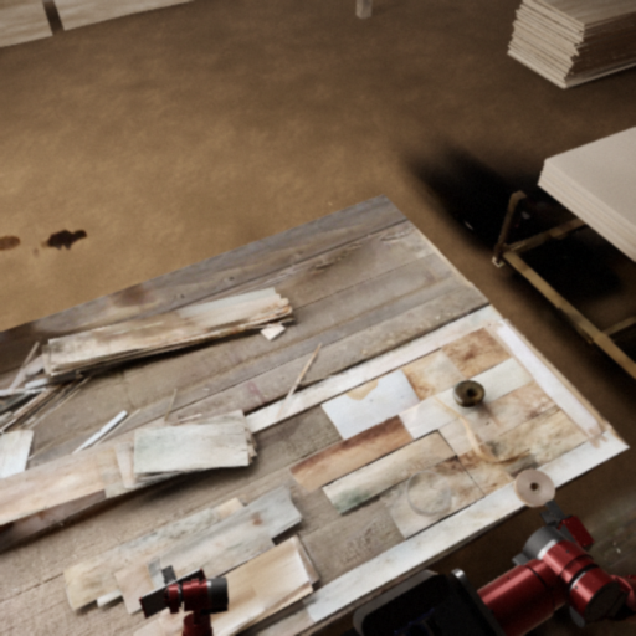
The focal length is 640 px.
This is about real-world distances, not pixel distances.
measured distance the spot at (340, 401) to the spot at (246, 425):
32 centimetres
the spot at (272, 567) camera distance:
175 centimetres
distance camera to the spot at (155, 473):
189 centimetres
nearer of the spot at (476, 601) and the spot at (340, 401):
the spot at (476, 601)
